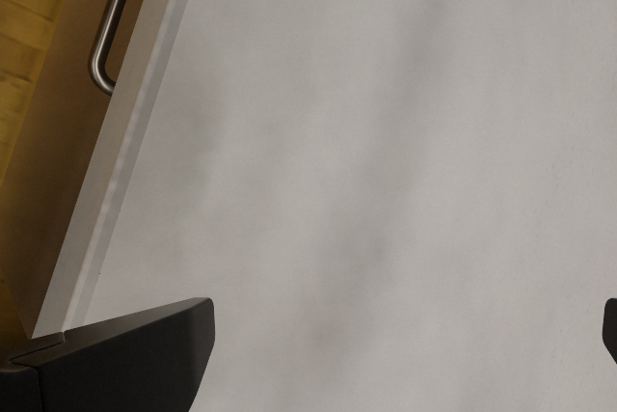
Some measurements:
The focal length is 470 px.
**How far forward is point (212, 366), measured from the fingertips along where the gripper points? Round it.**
I'd say 6 cm.

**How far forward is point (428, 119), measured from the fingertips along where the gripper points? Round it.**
I'd say 14 cm.

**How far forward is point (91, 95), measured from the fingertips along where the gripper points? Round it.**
I'd say 29 cm.

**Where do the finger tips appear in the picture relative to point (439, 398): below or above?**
In the picture, the finger tips are above point (439, 398).

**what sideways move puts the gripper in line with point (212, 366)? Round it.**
Probably 6 cm left.

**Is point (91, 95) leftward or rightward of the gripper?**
I'd say left.

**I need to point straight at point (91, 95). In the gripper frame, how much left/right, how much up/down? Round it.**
Move 22 cm left and 7 cm up.

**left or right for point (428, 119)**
right

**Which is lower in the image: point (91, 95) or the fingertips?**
In the image, the fingertips appear lower than point (91, 95).

